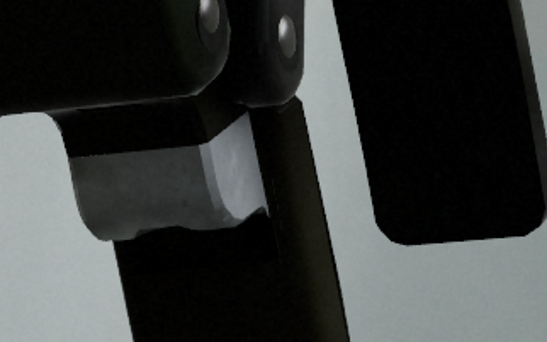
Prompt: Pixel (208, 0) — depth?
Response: Roughly 36.4 cm.

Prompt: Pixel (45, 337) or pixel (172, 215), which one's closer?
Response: Pixel (172, 215).

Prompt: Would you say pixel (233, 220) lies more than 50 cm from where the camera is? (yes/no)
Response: No.

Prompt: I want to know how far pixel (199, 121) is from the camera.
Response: Roughly 37.6 cm.

